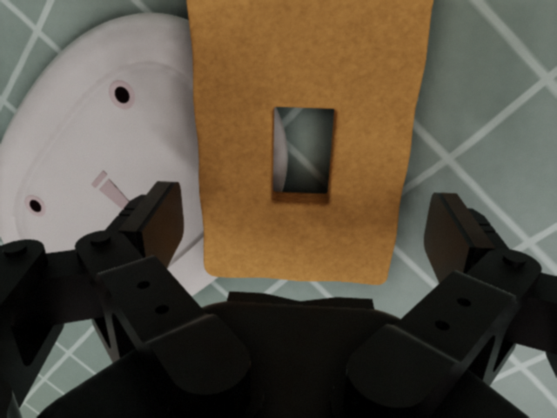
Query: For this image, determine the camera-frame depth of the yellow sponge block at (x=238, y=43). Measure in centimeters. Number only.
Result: 13.5
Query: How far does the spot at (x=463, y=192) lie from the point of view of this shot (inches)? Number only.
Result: 6.3
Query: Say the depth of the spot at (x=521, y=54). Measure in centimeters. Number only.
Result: 13.6
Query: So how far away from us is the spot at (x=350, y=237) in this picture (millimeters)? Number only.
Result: 163
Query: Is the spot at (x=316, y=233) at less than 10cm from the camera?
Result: nope
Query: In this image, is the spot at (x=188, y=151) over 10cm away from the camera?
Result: yep
